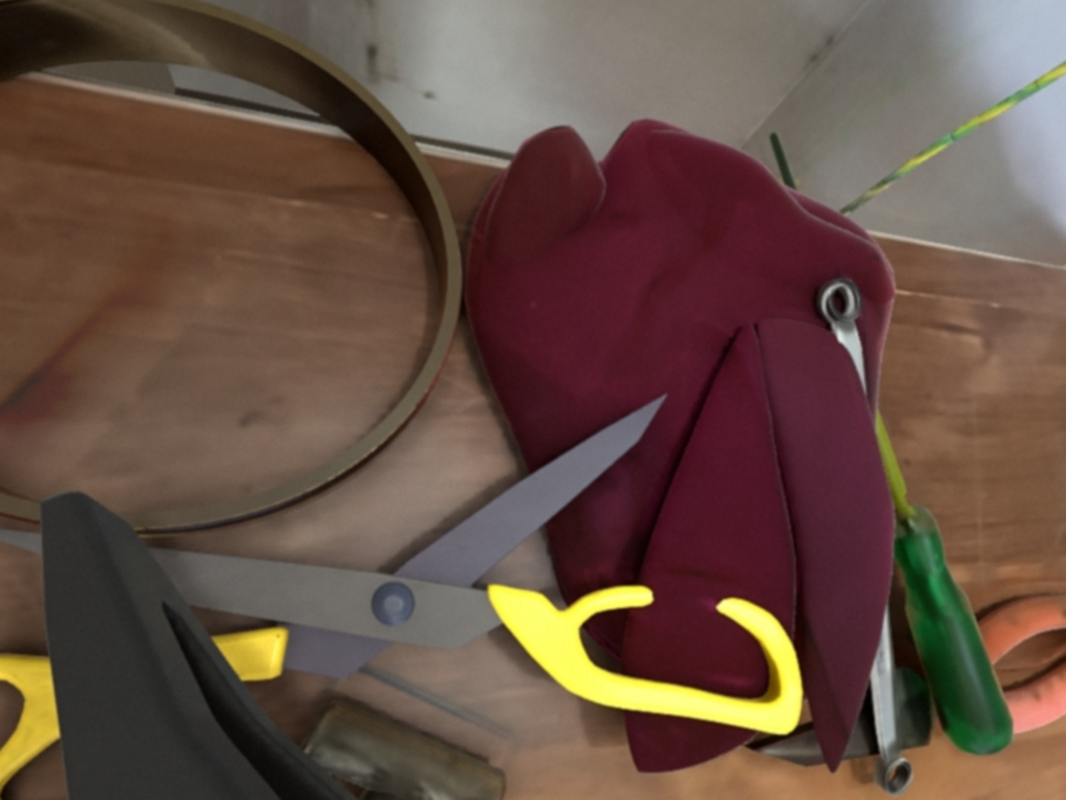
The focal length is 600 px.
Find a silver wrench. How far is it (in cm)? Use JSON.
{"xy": [885, 658], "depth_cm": 25.6}
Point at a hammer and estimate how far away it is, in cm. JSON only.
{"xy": [432, 784], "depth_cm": 18.4}
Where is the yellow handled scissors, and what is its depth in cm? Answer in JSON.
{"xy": [335, 631], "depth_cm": 18.5}
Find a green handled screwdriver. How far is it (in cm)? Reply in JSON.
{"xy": [922, 564], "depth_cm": 27.0}
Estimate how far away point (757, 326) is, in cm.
24.3
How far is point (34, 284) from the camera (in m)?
0.19
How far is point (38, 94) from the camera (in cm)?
20.4
